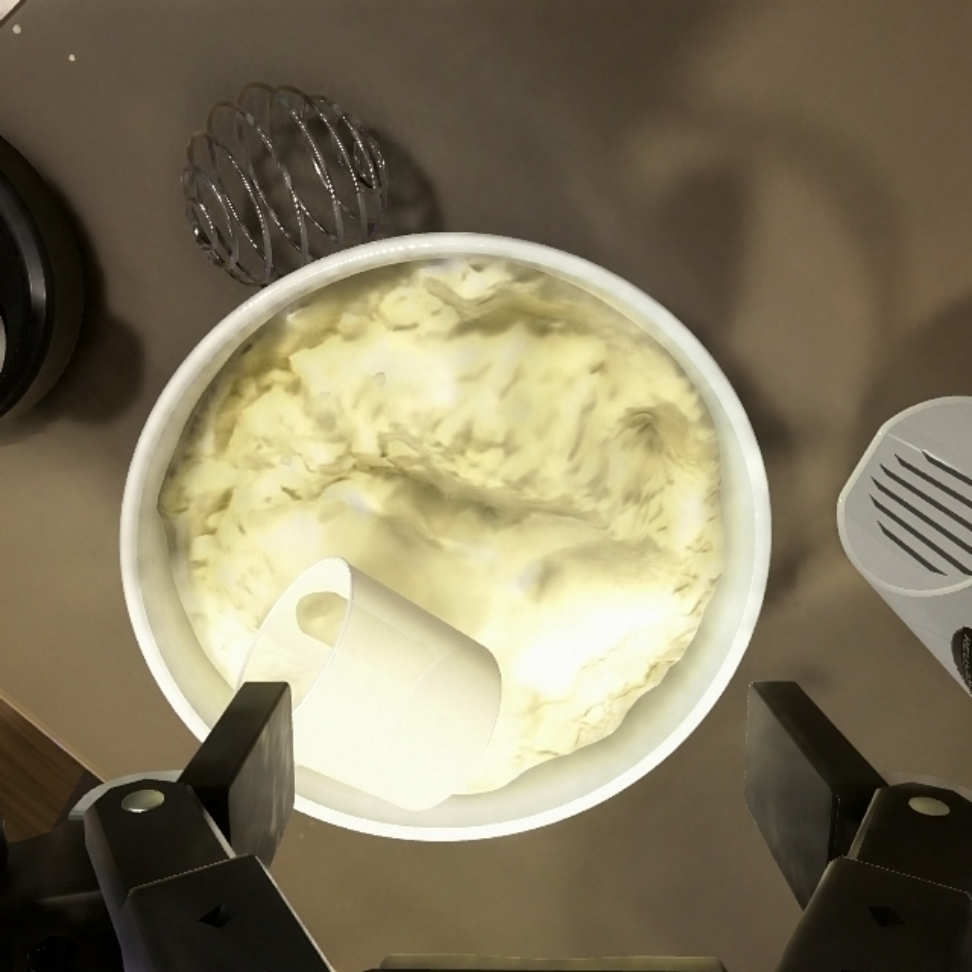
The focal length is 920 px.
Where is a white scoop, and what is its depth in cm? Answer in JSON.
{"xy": [409, 719], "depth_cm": 20.4}
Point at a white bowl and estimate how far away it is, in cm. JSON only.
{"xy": [676, 691], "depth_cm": 25.9}
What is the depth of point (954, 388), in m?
0.300
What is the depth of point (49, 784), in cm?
138.6
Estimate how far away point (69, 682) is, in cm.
31.1
